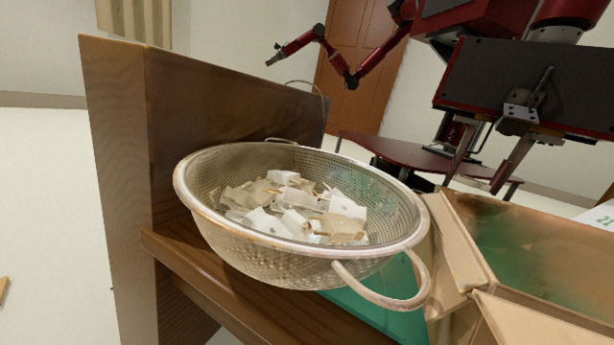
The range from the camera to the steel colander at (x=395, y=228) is 22.9 centimeters.
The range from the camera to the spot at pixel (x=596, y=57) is 18.7 centimeters.
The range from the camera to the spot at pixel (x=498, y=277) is 22.9 centimeters.
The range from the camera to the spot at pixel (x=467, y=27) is 66.2 centimeters.
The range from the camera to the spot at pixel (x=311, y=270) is 13.3 centimeters.
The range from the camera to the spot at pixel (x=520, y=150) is 23.1 centimeters.
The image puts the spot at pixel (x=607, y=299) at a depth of 19.4 centimeters.
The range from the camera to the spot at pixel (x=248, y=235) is 11.4 centimeters.
